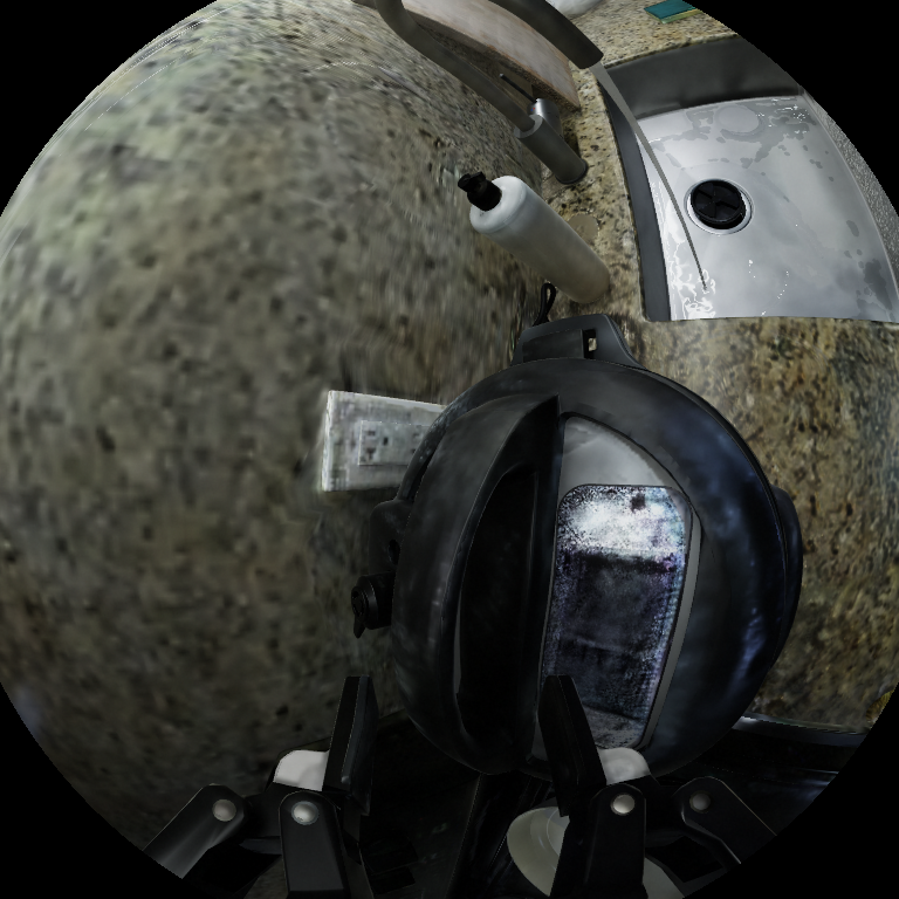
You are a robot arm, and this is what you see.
fingertips → the white soap bottle at pixel (554, 256)	322 mm
gap fingertips the spot at pixel (609, 246)	436 mm
Gripper-view vertical move to the spot at pixel (695, 331)	Up
